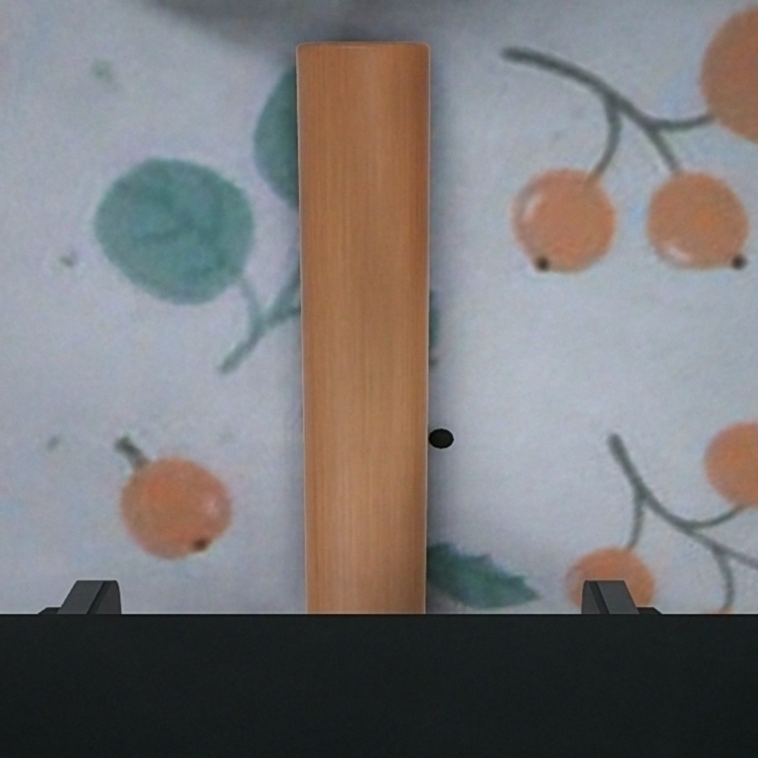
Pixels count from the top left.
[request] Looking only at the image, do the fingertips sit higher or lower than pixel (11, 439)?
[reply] Lower
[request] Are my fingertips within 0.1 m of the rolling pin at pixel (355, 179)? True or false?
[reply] True
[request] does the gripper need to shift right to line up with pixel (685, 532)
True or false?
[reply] True
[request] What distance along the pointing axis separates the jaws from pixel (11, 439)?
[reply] 0.041 m
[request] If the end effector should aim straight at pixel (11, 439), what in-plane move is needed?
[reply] Left by 0.077 m and up by 0.020 m
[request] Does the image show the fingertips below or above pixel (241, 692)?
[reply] Above
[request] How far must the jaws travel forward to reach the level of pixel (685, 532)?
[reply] 0.041 m
